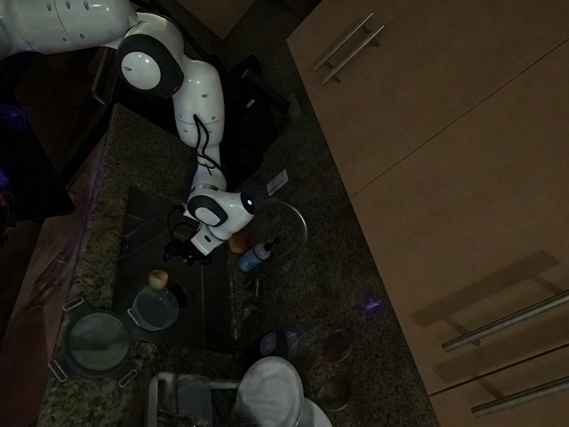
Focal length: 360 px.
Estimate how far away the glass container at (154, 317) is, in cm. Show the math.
Real span ≈ 14.3 cm
Edge pixels: (146, 286), (165, 327)
Span in pixels = √((165 - 146)² + (327 - 286)²) = 45 px
Distance = focal length × real span / span in pixels = 360 × 14.3 / 45 = 114.4 cm
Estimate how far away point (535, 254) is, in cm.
48.5
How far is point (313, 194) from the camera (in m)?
1.312
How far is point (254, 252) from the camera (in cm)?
127.9
